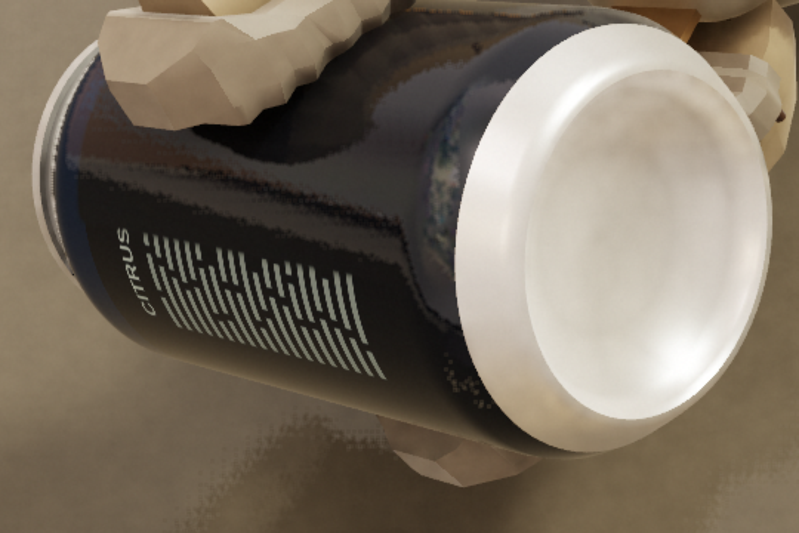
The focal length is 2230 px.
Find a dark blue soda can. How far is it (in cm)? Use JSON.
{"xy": [503, 173], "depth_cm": 29.8}
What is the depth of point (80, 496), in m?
0.455
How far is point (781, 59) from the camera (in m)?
0.387
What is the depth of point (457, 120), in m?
0.303
